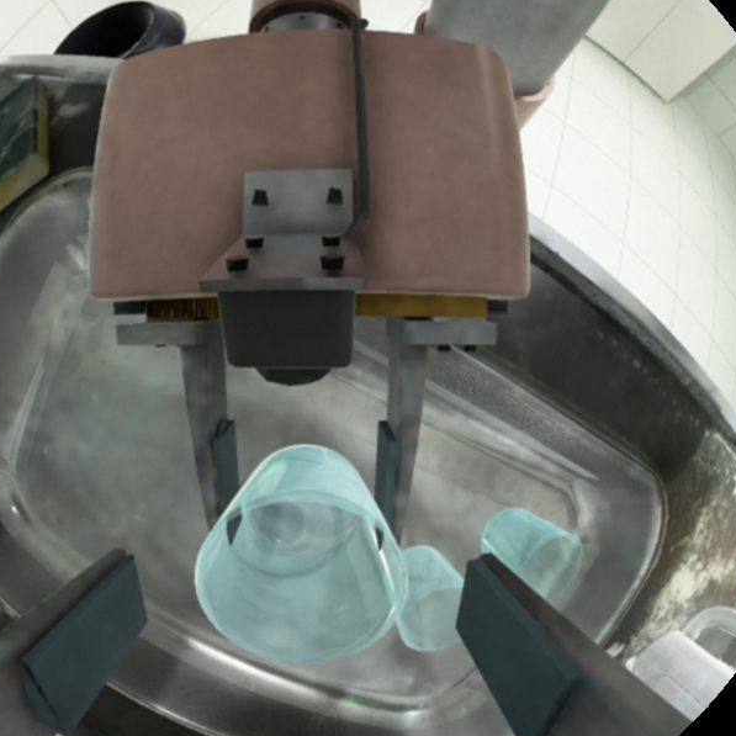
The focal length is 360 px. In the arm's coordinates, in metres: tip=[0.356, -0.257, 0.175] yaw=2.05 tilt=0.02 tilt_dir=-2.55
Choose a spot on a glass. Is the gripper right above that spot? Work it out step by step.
Glass: pixel (332, 607)
Going straight down, the gripper lands at: (307, 499)
Gap right in the picture ≈ 0.009 m
Gap up in the picture ≈ -0.026 m
Picture right, in the arm's axes = (cos(yaw), sin(yaw)) = (cos(2.05), sin(2.05)) = (-0.461, 0.887)
Picture up, in the arm's axes = (-sin(yaw), cos(yaw)) = (-0.887, -0.461)
Move = gap right × picture right + gap up × picture up = 0.009 × (-0.461, 0.887) + (-0.026) × (-0.887, -0.461) = (0.019, 0.020) m
Goal = tip + move = (0.356, -0.257) + (0.019, 0.020) = (0.375, -0.237) m
Distance to move = √(0.019² + 0.020²) = 0.028 m
Lined up (within 0.02 m)? 0.028 ≥ 0.02, so no
